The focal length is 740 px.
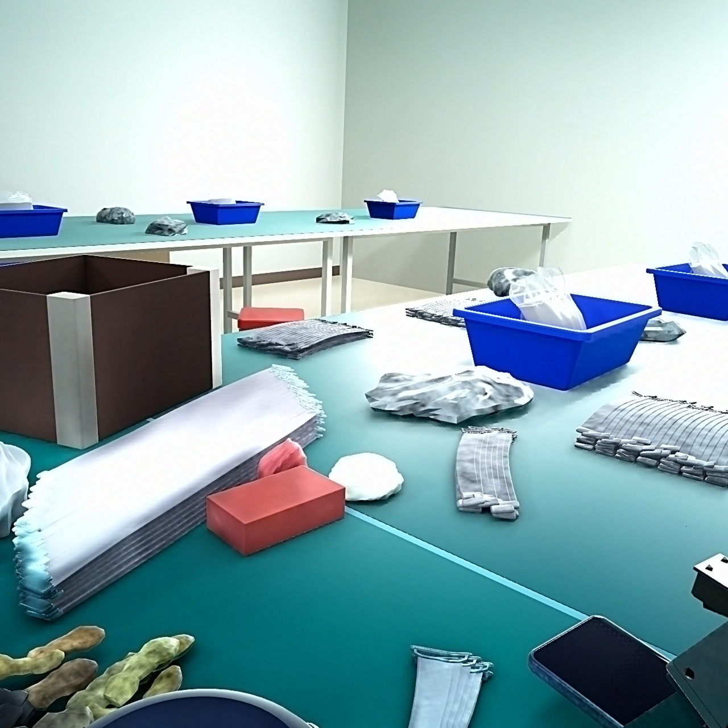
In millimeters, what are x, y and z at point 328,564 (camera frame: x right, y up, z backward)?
(-32, -182, -669)

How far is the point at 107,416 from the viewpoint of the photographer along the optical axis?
93.3cm

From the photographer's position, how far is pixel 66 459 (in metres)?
0.869

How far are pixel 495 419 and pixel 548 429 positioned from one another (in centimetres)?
7.8

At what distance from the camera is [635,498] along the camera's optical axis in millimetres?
832

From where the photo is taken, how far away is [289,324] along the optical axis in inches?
59.85

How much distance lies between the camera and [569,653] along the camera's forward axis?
486 millimetres

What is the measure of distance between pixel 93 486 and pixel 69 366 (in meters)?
0.220

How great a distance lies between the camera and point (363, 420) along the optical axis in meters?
1.047

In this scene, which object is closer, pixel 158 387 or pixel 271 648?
pixel 271 648

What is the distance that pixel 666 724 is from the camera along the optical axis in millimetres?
392

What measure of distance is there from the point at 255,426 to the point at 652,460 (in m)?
0.496

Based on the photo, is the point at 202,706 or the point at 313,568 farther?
the point at 313,568

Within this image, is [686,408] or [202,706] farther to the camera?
[686,408]

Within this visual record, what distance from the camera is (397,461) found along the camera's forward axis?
2.973ft

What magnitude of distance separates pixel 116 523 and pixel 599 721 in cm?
42.1

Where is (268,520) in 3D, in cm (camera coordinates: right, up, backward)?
(-8.9, -14.5, -68.5)
